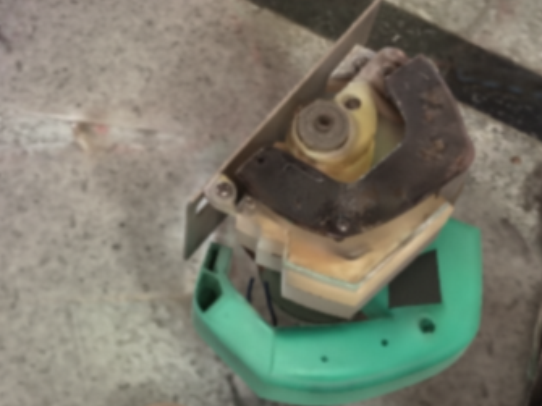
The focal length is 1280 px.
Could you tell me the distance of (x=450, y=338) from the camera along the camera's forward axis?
0.741 m

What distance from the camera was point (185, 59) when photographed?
0.991m

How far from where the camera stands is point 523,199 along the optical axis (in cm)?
93.0

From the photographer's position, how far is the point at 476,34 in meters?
1.002

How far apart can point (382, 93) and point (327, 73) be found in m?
0.042

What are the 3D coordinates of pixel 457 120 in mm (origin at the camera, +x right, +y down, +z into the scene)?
(104, -46, 723)

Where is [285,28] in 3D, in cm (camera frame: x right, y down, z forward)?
(1.1, -13.7, 100.5)

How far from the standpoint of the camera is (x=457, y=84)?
97.9cm

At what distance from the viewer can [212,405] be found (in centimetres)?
85.3

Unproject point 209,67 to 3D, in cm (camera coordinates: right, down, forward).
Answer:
(-4.8, -10.5, 98.7)

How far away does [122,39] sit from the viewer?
1.000 meters

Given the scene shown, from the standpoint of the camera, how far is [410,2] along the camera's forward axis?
3.338ft

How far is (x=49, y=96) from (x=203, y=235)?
0.256 m

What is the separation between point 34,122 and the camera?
96.3 cm
